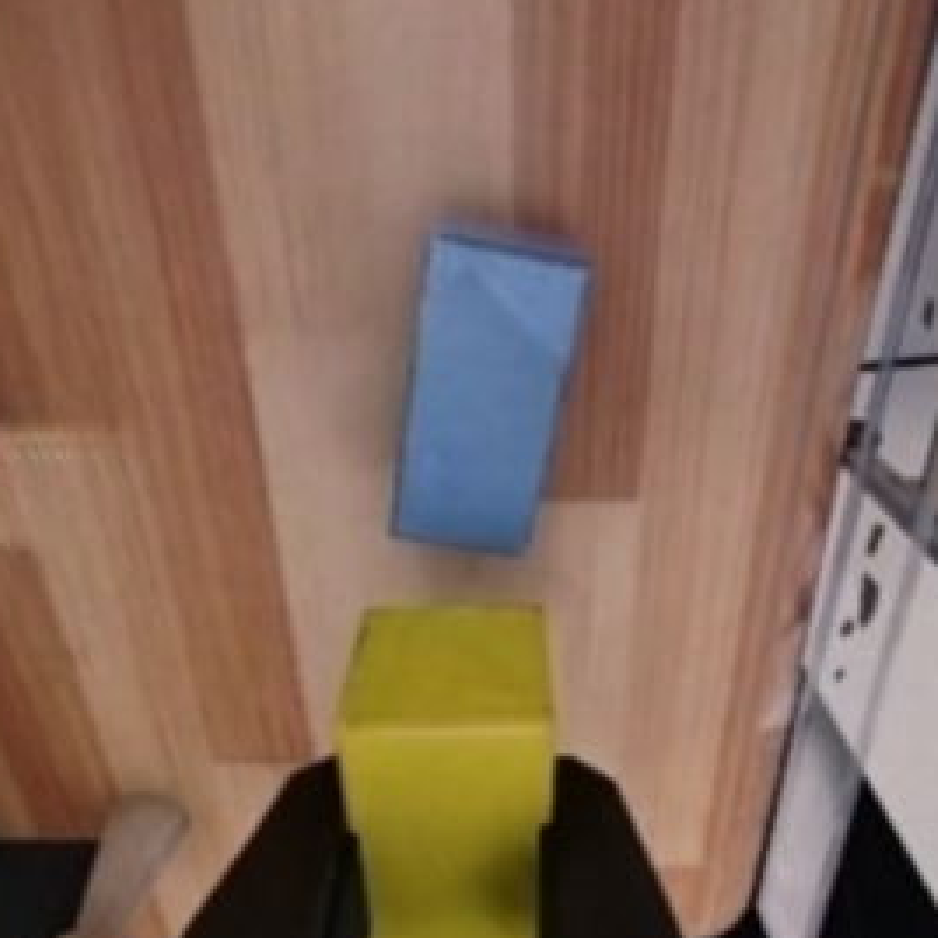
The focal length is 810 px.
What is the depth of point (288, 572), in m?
0.206
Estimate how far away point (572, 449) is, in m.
0.191
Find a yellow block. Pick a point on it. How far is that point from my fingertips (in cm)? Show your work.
Where the fingertips would meet: at (455, 806), depth ≈ 12.8 cm
Yellow block: at (460, 726), depth ≈ 10.3 cm
Ahead = object depth - fingertip depth = 10.3 - 12.8 = -2.5 cm
Right of the fingertips ≈ 0.2 cm
Down from the fingertips ≈ -1.7 cm
Straight-line distance = sqrt(ahead^2 + right^2 + down^2) = sqrt((-2.5)^2 + 0.2^2 + (-1.7)^2) = 3.0 cm
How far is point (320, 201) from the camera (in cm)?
16.3
